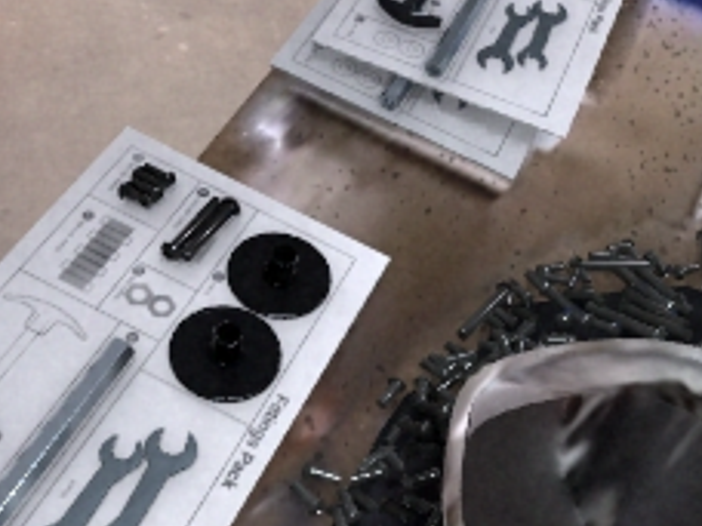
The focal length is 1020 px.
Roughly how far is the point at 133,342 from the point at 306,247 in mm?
148

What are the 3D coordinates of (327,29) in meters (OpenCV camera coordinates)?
(-0.020, -0.199, 0.883)

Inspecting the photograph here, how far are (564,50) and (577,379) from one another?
0.41m

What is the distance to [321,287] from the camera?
74.1 centimetres

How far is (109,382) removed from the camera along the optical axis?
2.155 ft

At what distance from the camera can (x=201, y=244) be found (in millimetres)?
736

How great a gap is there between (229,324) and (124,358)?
0.231 feet

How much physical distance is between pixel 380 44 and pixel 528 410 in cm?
40.3

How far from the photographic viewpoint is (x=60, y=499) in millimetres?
616

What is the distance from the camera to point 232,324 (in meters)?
0.68

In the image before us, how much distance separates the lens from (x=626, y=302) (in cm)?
77.2

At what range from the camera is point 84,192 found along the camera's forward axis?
0.76 meters

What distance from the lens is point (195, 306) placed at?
0.72 metres

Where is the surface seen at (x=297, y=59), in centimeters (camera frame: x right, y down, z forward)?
(-4.6, -17.3, 88.3)

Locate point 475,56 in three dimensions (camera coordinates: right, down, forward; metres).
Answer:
(0.107, -0.177, 0.886)

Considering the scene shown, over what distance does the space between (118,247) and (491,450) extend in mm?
315

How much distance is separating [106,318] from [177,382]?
6.8 centimetres

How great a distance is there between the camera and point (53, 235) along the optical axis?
2.391ft
